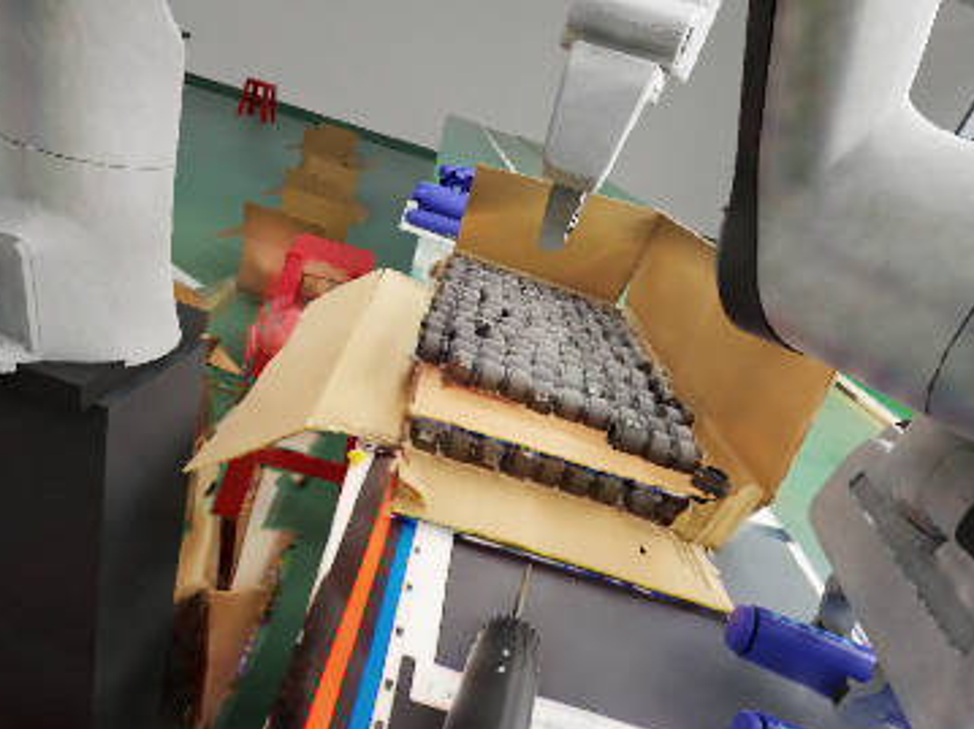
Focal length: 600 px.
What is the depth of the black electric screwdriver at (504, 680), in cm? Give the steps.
Actual size ≈ 3.4 cm
Edge pixels: (464, 667), (536, 691)
Size in pixels = √((536 − 464)² + (691 − 667)²) = 76 px
Distance from the camera = focal length × actual size / size in pixels = 600 × 3.4 / 76 = 26.8 cm
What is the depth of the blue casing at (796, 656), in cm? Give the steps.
Actual size ≈ 3.2 cm
Edge pixels: (788, 680), (808, 626)
Size in pixels = √((808 − 788)² + (680 − 626)²) = 58 px
Distance from the camera = focal length × actual size / size in pixels = 600 × 3.2 / 58 = 33.1 cm
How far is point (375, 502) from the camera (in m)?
0.410
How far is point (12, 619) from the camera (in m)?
0.536
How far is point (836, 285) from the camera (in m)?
0.224
